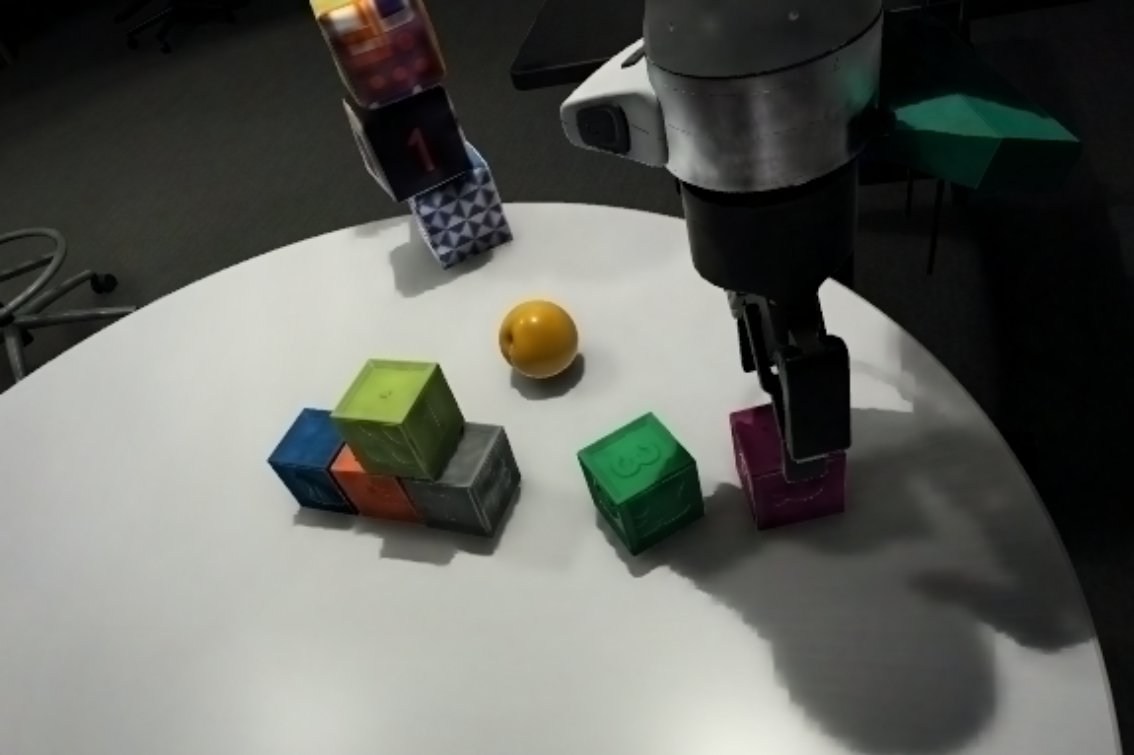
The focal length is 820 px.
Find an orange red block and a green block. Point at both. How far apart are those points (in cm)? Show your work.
Orange red block: pixel (385, 497), depth ≈ 57.2 cm
Green block: pixel (616, 468), depth ≈ 49.8 cm
Gap in the image plane ≈ 15.6 cm
Depth gap = 57.2 - 49.8 = 7.4 cm
Straight-line distance = √(gap in the image plane² + depth gap²) = √(15.6² + 7.4²) = 17.3 cm
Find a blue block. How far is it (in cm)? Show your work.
Location: (306, 442)
Edge pixels: (298, 416), (317, 510)
Apparent size = √((317 - 298)² + (510 - 416)²) = 96 px
Real size ≈ 7.1 cm
Distance = focal length · real size / apparent size = 820 · 7.1 / 96 = 60.6 cm
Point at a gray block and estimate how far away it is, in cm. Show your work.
Location: (484, 468)
Edge pixels: (426, 525), (512, 449)
Apparent size = √((512 - 426)² + (525 - 449)²) = 115 px
Real size ≈ 8.1 cm
Distance = focal length · real size / apparent size = 820 · 8.1 / 115 = 57.8 cm
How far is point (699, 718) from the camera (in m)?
0.438
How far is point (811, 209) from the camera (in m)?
0.333
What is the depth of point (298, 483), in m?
0.601
